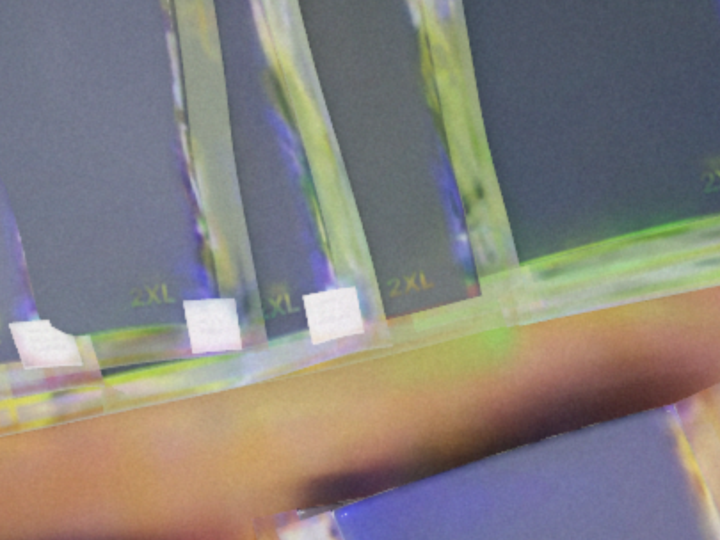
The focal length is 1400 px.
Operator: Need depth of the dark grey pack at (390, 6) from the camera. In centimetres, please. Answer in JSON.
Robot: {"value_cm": 103.8}
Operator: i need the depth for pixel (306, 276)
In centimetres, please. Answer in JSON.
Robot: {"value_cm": 100.8}
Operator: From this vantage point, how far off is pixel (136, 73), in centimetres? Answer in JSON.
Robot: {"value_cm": 104.8}
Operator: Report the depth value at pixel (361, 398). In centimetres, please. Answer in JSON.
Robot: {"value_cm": 103.0}
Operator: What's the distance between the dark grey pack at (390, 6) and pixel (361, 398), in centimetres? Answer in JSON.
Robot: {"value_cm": 29.2}
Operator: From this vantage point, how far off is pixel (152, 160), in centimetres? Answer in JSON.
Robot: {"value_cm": 103.3}
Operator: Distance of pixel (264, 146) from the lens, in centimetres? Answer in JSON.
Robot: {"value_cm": 103.3}
